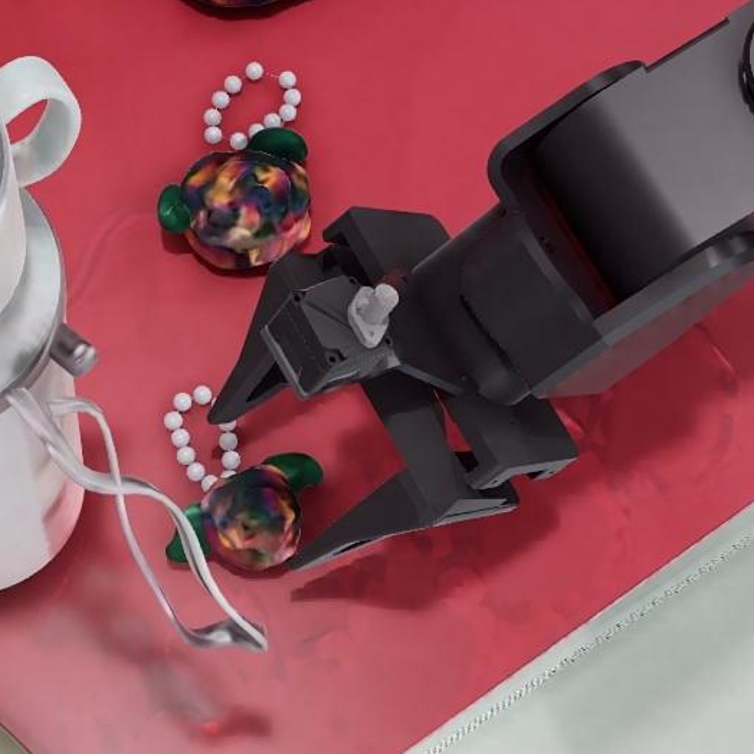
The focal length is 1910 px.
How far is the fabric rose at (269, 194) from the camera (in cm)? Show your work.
Physical span: about 4.4 cm
Opposite edges: (228, 151), (307, 233)
Span in the image = sqrt((307 - 228)^2 + (233 - 151)^2) = 114 px
Distance from the camera = focal length * physical span / span in the image = 1910 * 4.4 / 114 = 73.7 cm
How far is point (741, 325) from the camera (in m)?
0.77
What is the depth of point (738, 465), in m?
0.75
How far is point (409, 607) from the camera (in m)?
0.71
